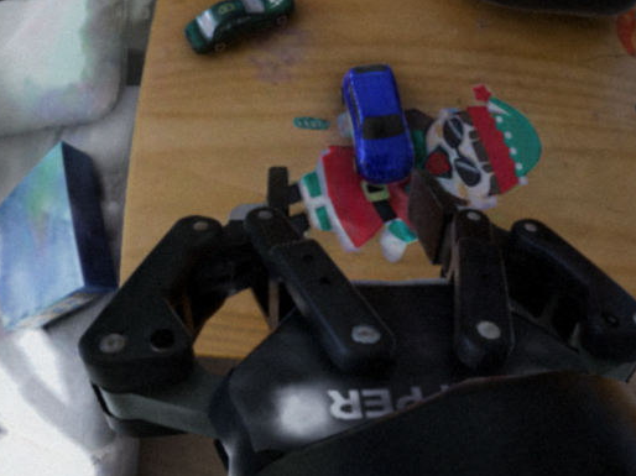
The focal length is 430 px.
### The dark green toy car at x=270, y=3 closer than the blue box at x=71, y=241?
yes

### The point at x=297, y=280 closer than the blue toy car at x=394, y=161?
yes

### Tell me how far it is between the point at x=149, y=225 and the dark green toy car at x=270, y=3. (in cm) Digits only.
15.5

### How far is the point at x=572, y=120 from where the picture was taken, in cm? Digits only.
24.3

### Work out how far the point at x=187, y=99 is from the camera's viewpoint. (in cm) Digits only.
24.8

